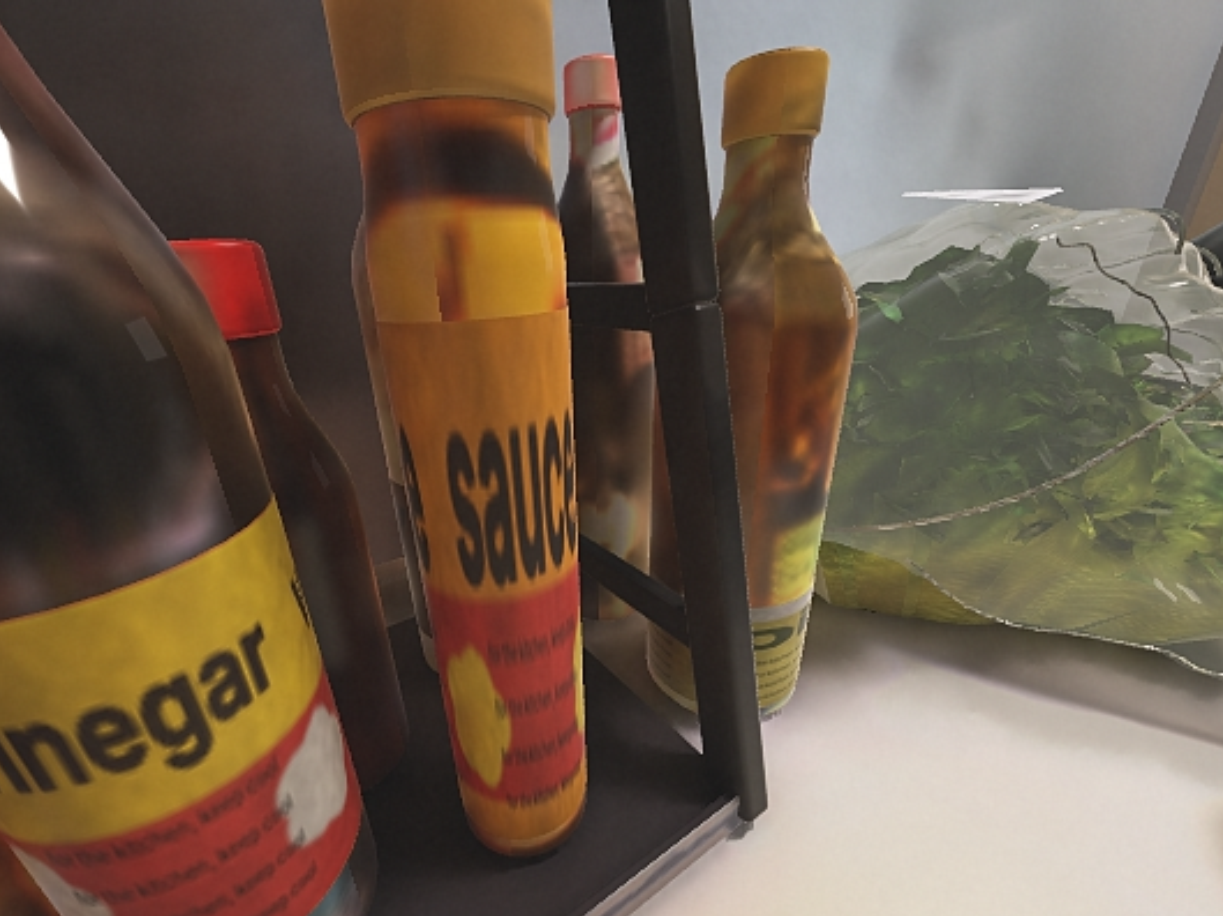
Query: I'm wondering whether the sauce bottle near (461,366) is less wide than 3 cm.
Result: no
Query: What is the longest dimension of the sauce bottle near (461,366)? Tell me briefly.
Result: The span of the sauce bottle near (461,366) along its longest direction is 21.6 cm.
